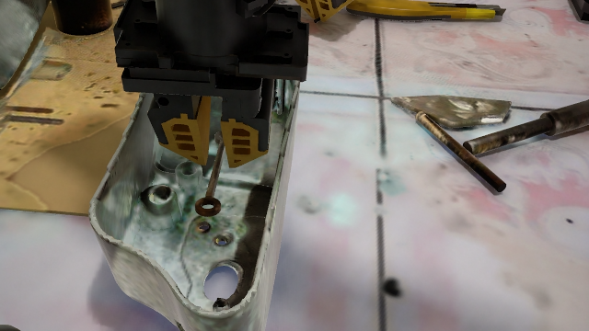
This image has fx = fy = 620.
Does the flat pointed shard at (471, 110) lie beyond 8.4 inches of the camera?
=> Yes
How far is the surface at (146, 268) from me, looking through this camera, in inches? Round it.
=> 11 inches
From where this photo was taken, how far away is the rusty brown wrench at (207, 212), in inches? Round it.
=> 15 inches
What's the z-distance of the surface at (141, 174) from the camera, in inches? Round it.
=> 15 inches
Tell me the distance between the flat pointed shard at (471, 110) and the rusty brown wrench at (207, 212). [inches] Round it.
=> 9 inches
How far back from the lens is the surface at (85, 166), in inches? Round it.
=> 17 inches
